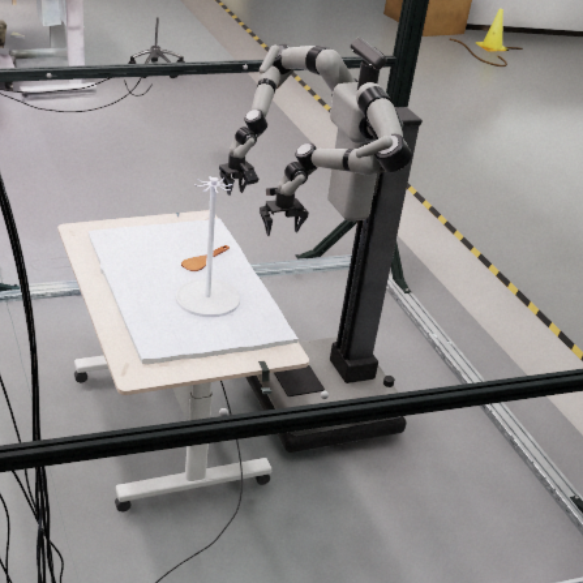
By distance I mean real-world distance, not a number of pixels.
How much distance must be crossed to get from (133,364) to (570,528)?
165.0 centimetres

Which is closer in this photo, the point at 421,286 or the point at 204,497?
the point at 204,497

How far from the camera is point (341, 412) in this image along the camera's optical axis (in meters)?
2.055

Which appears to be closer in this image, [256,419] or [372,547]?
[256,419]

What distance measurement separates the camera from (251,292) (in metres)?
3.093

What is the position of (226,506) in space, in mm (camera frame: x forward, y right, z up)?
(3147, -222, -734)

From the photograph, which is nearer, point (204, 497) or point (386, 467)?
point (204, 497)

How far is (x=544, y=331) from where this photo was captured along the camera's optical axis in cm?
431.3

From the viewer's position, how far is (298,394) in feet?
11.146

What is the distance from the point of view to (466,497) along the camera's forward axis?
333.0 cm

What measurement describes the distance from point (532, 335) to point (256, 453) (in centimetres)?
155.6

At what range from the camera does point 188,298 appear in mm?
3008

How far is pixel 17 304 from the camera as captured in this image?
4002mm

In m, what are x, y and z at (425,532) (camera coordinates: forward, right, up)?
(3.161, 0.457, -0.821)

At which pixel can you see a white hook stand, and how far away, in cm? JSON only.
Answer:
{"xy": [189, 300], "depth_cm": 299.7}

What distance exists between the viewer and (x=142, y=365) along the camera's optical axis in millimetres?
2734

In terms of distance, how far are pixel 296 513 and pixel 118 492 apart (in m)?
0.613

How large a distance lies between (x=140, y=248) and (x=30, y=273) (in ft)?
3.848
